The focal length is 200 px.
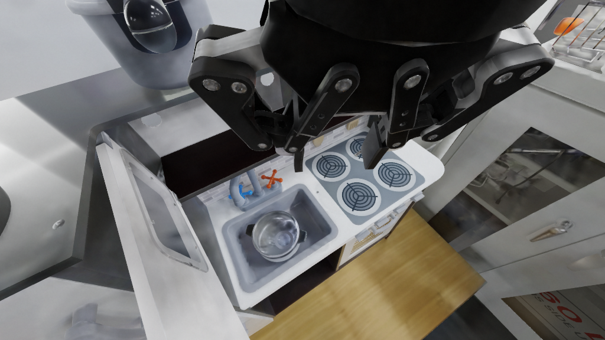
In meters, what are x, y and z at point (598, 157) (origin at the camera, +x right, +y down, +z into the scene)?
(0.758, -0.033, 0.520)

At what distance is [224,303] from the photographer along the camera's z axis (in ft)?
0.738

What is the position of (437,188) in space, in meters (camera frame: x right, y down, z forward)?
(0.666, 0.089, 1.003)

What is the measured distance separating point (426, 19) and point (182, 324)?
0.625ft

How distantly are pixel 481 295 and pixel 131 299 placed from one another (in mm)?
1489

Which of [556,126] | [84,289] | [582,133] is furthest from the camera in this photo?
[556,126]

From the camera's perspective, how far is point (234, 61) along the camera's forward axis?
7.5 centimetres

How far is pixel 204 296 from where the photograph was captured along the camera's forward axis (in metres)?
0.191

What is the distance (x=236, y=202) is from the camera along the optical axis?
0.435 meters

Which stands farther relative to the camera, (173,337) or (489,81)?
(173,337)

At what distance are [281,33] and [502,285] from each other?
1.380 m

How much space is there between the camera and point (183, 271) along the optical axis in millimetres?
184

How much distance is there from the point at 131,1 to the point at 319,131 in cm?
15.2

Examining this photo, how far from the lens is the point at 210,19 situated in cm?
23.6

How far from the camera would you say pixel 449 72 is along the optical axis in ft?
0.261

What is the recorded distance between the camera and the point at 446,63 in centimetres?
7.5

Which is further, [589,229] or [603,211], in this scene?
[589,229]

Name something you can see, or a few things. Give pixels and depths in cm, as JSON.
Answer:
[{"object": "dish rack", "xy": [599, 2], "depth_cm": 46.5}, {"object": "grey pot", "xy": [264, 231], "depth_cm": 58.3}, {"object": "faucet", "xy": [239, 201], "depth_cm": 43.6}, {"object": "microwave door", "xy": [194, 305], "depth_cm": 16.3}]
